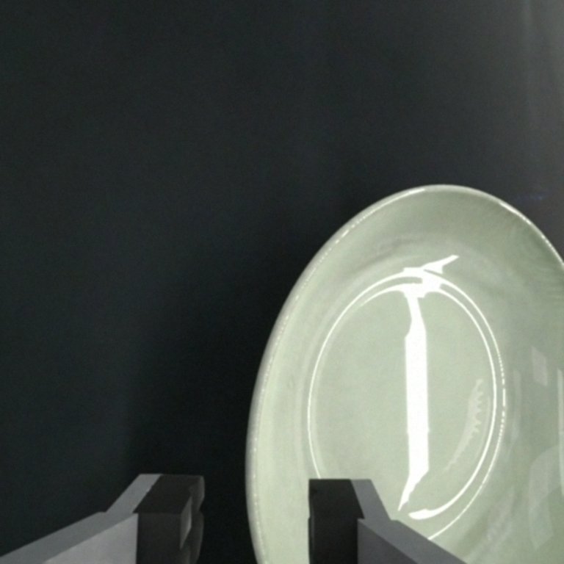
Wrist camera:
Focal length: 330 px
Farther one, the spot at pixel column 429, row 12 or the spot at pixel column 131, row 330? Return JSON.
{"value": "spot at pixel column 429, row 12"}

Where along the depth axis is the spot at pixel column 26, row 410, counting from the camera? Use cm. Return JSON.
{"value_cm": 10.0}

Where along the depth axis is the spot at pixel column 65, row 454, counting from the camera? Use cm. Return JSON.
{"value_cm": 10.3}

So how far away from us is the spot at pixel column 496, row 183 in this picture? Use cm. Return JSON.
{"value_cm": 20.0}

